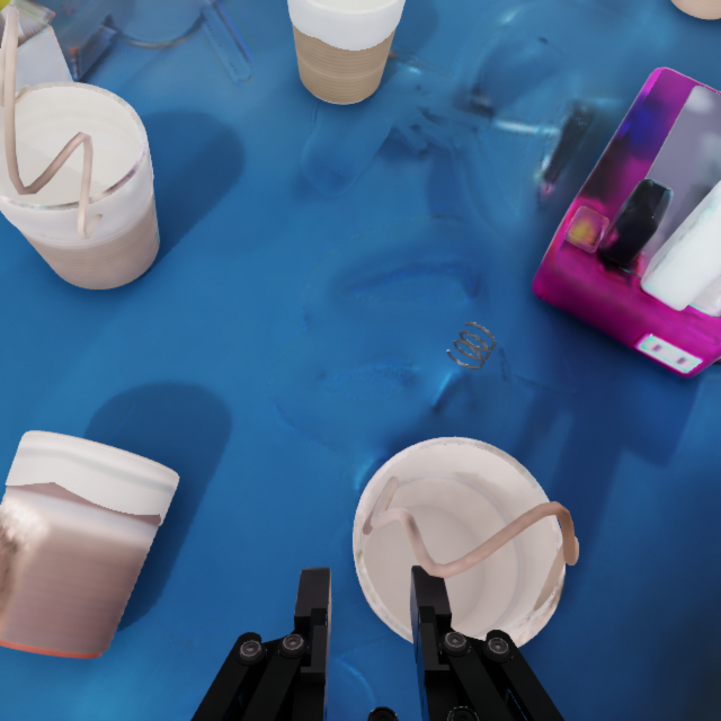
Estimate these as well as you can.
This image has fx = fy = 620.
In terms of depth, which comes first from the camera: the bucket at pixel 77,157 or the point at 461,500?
The point at 461,500, by the look of it.
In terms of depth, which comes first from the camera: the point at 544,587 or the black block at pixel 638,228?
The point at 544,587, by the look of it.
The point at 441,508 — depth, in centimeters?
27.5cm or so.
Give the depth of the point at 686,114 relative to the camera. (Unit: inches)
Estimated at 14.4in.
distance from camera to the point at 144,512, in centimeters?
22.8cm.
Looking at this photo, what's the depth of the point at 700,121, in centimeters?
36.5cm, roughly.
